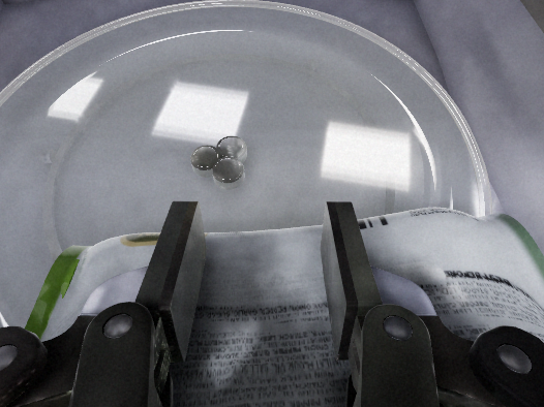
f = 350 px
**Question:** How far ahead of your fingertips is the surface at (245, 151), counting only the way the gripper faces? Give it in centimeters. No need to be exact.
**Answer:** 8 cm

**Question:** How far ahead of your fingertips is the surface at (104, 20), counting only the way the gripper faces? Give it in centimeters. No need to be exact.
**Answer:** 18 cm

**Question:** How much lateral travel brings the tool tip in line with the surface at (245, 151)? Give it in centimeters. No need to be exact.
**Answer:** Left by 1 cm

**Question:** How far laterally do the gripper fingers have to travel to be aligned with the surface at (104, 20)? Give it in centimeters. No need to be exact.
**Answer:** Left by 11 cm

